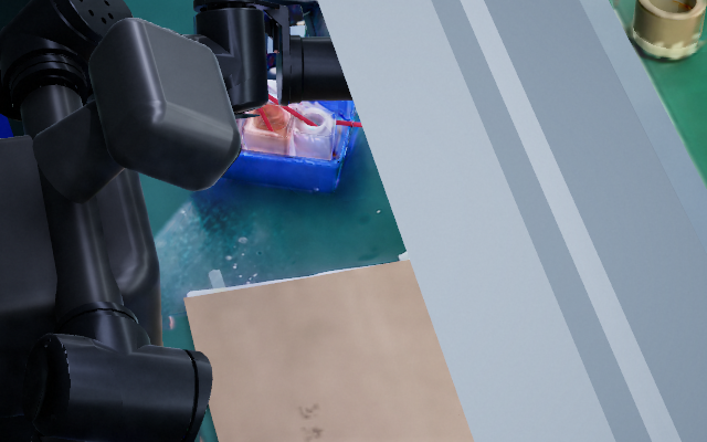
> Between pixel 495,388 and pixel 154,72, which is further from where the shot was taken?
pixel 154,72
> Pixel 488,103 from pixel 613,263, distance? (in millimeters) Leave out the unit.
159
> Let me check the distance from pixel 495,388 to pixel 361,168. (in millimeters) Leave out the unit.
1641
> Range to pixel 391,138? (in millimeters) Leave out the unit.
1114
